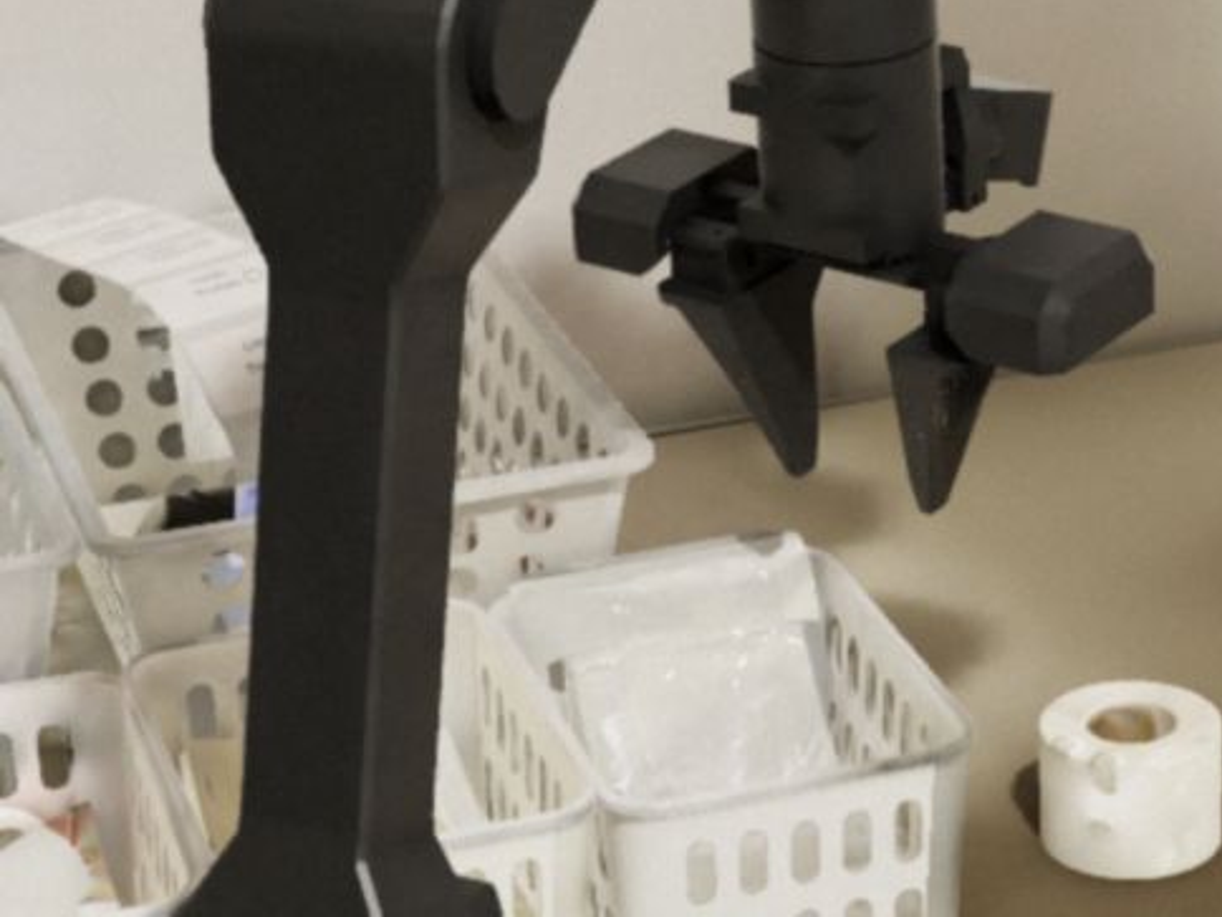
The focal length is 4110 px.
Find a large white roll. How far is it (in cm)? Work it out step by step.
Pixel: (1099, 776)
Edge pixels: (1040, 780), (1221, 780)
Apparent span = 1221 - 1040 = 181 px
True span ≈ 5.9 cm
Distance from the camera = focal length · true span / apparent span = 4110 · 5.9 / 181 = 134.0 cm
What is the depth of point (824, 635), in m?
1.390
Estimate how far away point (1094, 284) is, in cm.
122.1
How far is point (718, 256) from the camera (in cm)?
128.9
